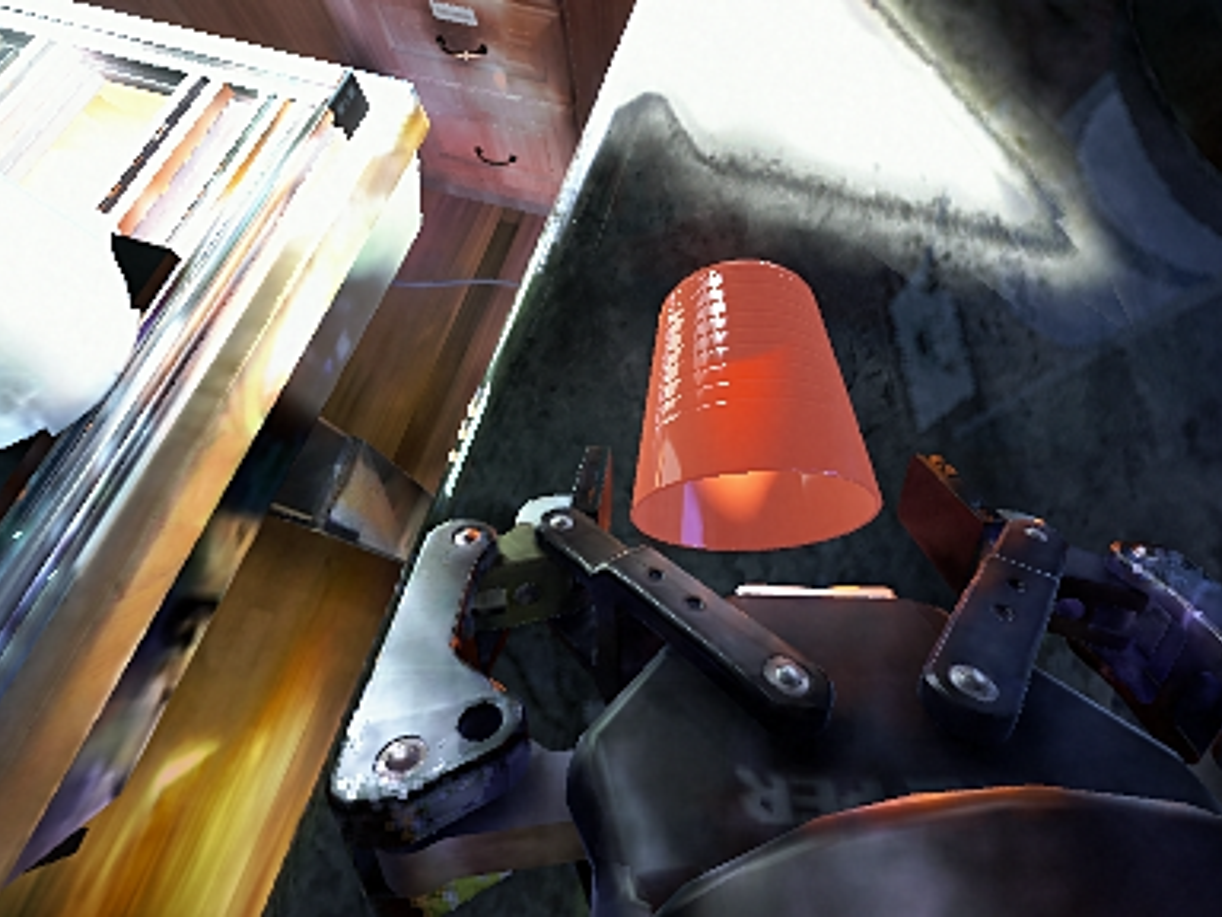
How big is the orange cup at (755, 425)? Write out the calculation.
Real size ~ 10.3 cm
Endpoints: (755, 261), (755, 550)
Size in the image = 550 - 261 = 289 px
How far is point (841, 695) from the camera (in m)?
0.078
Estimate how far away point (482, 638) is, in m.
0.114
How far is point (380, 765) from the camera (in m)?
0.065
